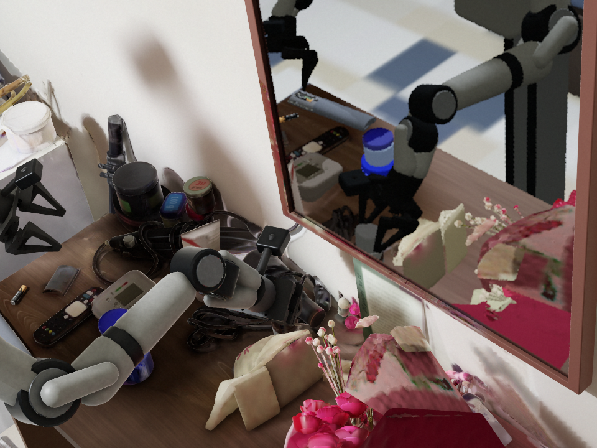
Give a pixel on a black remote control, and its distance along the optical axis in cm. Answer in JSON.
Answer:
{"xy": [43, 333], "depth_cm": 205.2}

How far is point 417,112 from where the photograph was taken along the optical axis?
4.941 feet

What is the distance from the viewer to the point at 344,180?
5.695 feet

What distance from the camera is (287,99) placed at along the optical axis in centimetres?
173.4

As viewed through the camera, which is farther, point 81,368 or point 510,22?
point 81,368

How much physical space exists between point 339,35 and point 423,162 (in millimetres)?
203

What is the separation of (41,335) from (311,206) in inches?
22.02

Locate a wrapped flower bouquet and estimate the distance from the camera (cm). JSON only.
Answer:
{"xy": [430, 415], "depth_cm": 153.3}

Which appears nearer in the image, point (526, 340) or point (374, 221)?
point (526, 340)

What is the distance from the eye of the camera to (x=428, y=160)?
5.069ft

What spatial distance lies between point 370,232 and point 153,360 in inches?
18.76

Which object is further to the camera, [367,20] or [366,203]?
[366,203]

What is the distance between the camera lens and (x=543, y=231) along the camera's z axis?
144.2 cm

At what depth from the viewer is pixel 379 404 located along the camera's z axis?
1.52 m

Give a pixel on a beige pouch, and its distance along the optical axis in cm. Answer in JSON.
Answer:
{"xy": [240, 391], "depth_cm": 178.8}

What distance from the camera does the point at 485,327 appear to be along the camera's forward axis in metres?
1.66

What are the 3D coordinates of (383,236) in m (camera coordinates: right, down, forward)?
(0.127, 0.019, 1.740)

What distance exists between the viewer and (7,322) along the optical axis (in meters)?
2.10

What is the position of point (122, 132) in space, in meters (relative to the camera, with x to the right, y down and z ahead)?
(-0.350, -0.182, 2.307)

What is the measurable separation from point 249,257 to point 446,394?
561 mm
